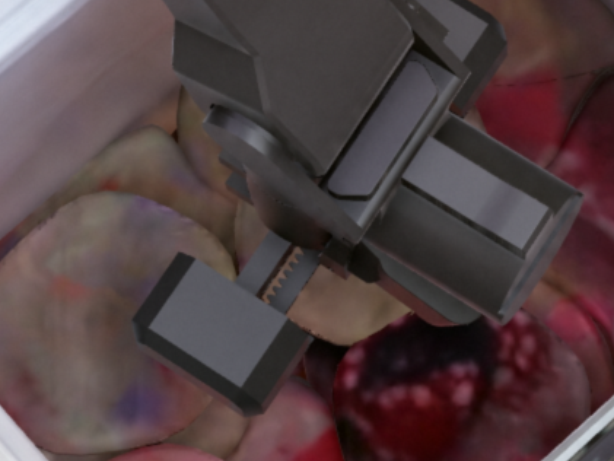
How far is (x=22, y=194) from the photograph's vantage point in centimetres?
158.3

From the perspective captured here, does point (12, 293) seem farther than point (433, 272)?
Yes

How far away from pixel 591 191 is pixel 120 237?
0.221 meters

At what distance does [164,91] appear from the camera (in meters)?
1.631

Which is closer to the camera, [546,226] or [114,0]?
[546,226]

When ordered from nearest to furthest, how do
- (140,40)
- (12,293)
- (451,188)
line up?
(451,188) → (140,40) → (12,293)

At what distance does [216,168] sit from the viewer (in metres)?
1.656

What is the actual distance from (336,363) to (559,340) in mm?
103

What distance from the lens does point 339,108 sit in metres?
1.247

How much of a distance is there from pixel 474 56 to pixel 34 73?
0.175 m

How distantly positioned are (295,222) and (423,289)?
0.056 meters

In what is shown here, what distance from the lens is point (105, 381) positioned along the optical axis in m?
1.618

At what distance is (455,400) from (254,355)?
0.240 meters

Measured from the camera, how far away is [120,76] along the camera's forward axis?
153.0 centimetres

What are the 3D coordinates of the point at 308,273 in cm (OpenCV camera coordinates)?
(0.1, 1.7, 142.1)

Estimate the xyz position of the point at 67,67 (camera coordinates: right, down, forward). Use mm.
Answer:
(-95, -65, 1437)

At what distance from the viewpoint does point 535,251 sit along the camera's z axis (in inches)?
51.31

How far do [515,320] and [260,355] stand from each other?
0.254 meters

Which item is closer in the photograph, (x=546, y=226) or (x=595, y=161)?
(x=546, y=226)

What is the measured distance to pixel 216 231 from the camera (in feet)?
5.439

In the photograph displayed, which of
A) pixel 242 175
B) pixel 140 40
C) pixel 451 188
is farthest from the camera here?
pixel 140 40

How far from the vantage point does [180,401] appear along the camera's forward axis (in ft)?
5.298

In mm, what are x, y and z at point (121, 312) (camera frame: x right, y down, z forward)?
(-83, 37, 1622)
